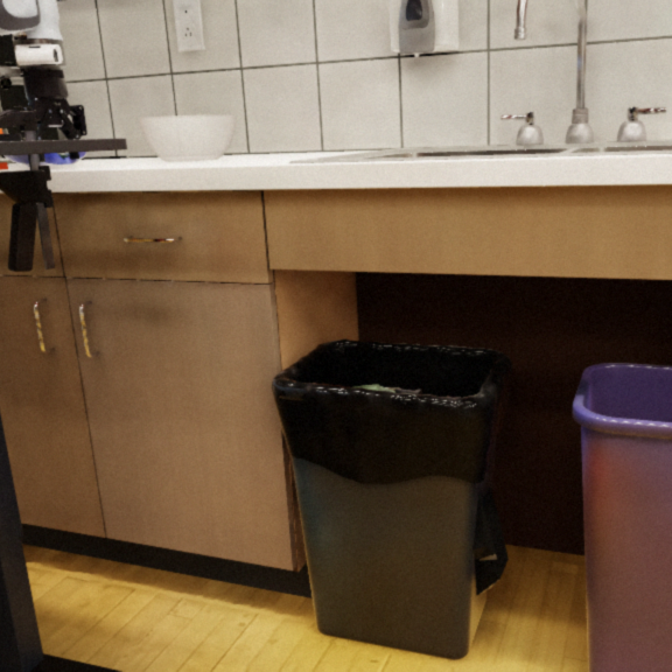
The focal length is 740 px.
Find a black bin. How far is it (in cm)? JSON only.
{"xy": [377, 484], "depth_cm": 124.5}
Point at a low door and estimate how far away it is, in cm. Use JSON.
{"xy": [190, 491], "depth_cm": 144.1}
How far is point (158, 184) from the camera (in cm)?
124.1
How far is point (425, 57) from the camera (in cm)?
165.4
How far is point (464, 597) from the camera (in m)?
1.274
